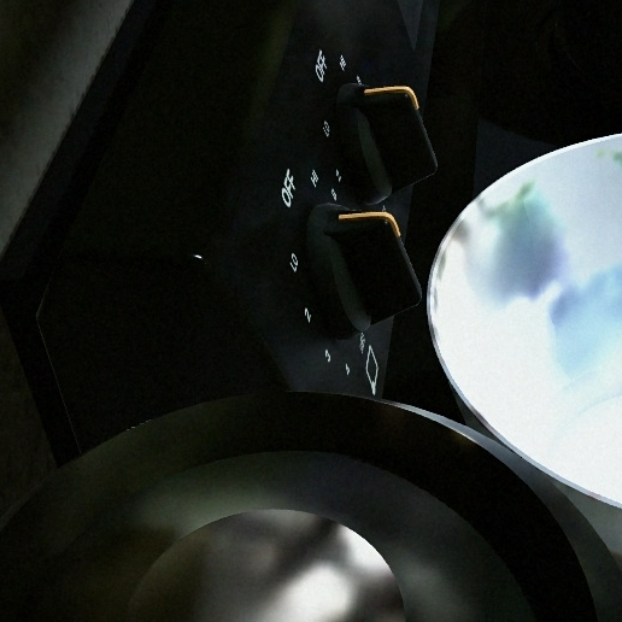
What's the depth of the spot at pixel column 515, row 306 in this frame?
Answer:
62.5 cm
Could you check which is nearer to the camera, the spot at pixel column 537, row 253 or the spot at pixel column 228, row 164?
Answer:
The spot at pixel column 228, row 164
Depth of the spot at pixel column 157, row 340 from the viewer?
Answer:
37.9 cm
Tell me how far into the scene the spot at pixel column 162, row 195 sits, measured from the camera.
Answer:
37.5 cm
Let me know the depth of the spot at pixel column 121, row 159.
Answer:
39.1 cm
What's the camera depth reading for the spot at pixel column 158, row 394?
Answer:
39.6 cm
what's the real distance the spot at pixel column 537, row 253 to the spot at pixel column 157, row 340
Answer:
29.7 cm
